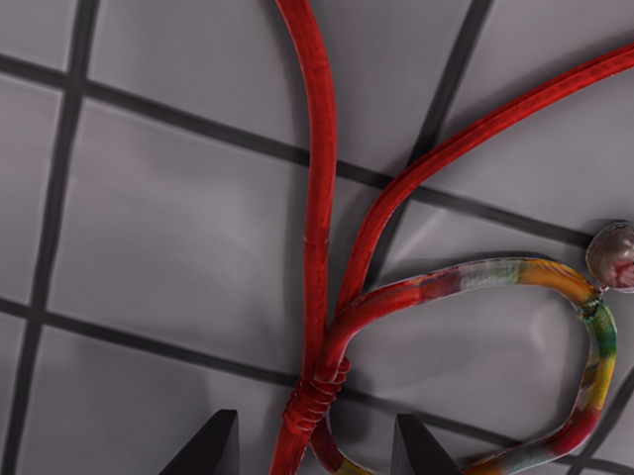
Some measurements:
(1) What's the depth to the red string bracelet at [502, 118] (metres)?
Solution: approximately 0.093 m
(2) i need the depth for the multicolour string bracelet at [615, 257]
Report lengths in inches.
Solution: approximately 4.0 in
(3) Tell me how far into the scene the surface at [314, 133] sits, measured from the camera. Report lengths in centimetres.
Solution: approximately 9.4 cm
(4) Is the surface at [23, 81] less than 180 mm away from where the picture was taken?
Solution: yes
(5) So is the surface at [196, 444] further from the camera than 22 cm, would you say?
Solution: no
